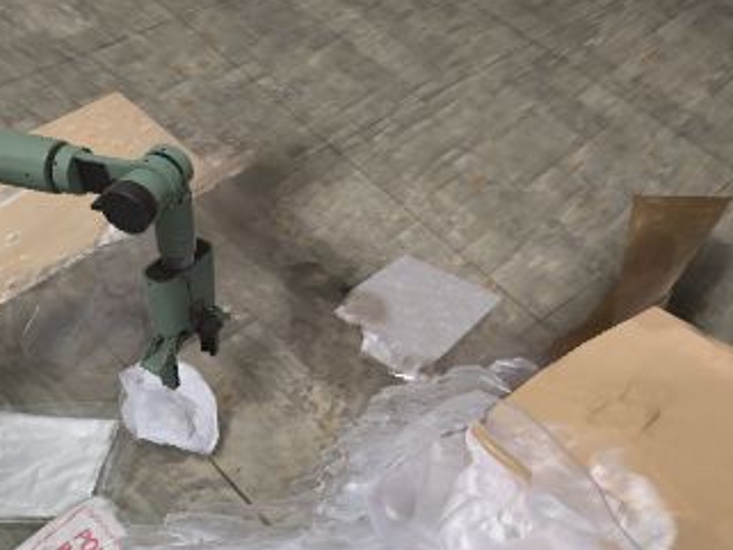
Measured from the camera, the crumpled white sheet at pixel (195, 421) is 1.26 m away.
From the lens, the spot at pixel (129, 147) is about 1.77 m away.
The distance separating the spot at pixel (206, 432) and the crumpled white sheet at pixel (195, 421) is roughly 0.04 m.
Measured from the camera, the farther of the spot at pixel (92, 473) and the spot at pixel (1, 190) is the spot at pixel (1, 190).
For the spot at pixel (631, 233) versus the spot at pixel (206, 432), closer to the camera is the spot at pixel (206, 432).
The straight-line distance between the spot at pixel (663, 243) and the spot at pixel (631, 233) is 0.15 m.
